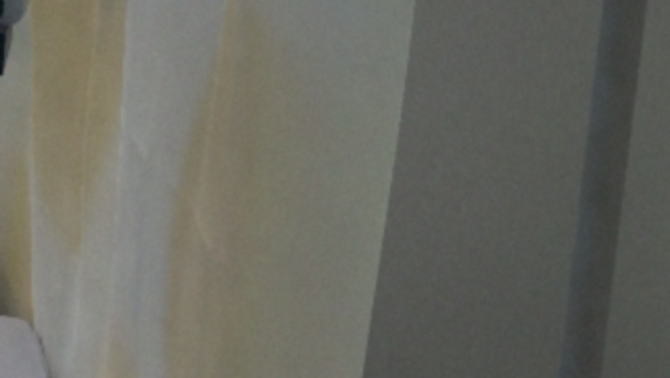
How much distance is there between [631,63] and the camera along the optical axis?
174.0cm

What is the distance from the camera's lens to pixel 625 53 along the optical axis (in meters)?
1.737

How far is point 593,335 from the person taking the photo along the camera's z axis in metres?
1.773

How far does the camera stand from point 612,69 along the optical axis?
1.739 m

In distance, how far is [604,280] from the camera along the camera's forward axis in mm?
1767

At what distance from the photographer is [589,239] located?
176.1 centimetres

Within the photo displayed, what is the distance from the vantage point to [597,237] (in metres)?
1.760
